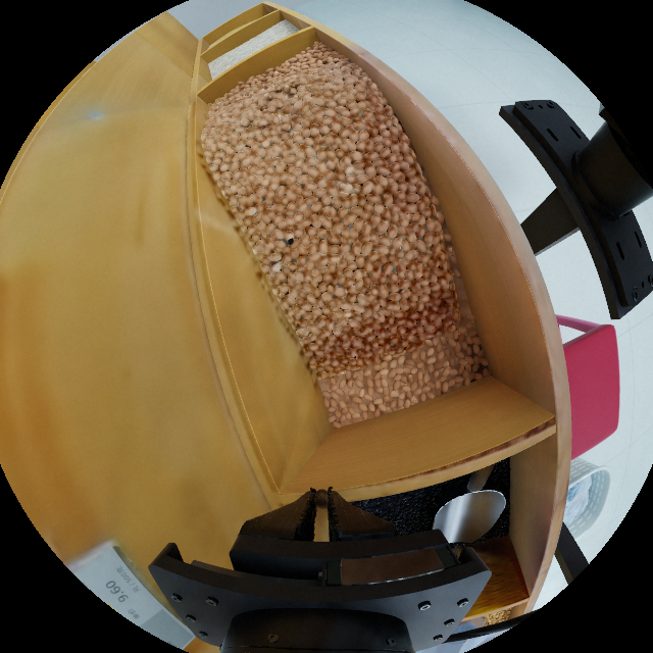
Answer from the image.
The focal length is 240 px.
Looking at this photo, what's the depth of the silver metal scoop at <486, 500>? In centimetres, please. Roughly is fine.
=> ~23 cm
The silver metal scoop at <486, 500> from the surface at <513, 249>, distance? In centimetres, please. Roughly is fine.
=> ~33 cm
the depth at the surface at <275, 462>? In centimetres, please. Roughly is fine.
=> ~20 cm
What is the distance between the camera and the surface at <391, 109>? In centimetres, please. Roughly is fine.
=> ~19 cm
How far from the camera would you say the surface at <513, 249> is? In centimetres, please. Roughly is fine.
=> ~13 cm
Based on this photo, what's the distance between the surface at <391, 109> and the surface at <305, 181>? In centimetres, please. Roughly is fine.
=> ~13 cm
